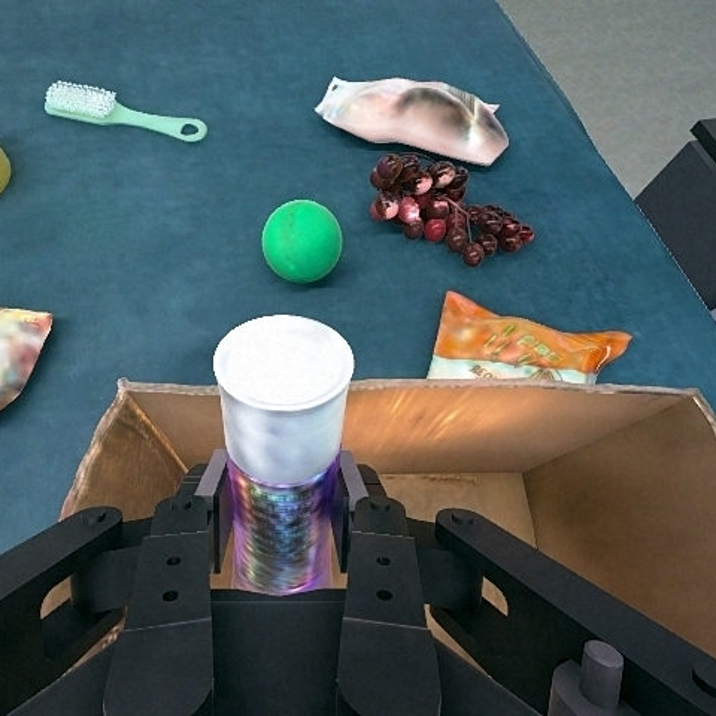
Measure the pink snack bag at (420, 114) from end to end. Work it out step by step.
Actual size ≈ 18.0 cm
Edges: (325, 94), (505, 133)
Size in the image = √((505 - 325)² + (133 - 94)²) = 184 px
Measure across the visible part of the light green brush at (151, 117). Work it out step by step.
Actual size ≈ 16.2 cm
Edges: (48, 95), (207, 129)
Size in the image = √((207 - 48)² + (129 - 95)²) = 163 px
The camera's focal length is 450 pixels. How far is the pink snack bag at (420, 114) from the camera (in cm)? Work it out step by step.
Depth = focal length · actual size / size in the image = 450 · 18.0 / 184 = 44.0 cm
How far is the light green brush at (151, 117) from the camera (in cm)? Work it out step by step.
Depth = focal length · actual size / size in the image = 450 · 16.2 / 163 = 44.7 cm
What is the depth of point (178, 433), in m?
0.214
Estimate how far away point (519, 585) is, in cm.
8.3
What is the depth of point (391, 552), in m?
0.082
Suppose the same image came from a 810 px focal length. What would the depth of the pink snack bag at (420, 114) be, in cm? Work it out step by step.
Depth = focal length · actual size / size in the image = 810 · 18.0 / 184 = 79.2 cm
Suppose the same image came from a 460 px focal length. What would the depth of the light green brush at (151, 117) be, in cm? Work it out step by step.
Depth = focal length · actual size / size in the image = 460 · 16.2 / 163 = 45.7 cm
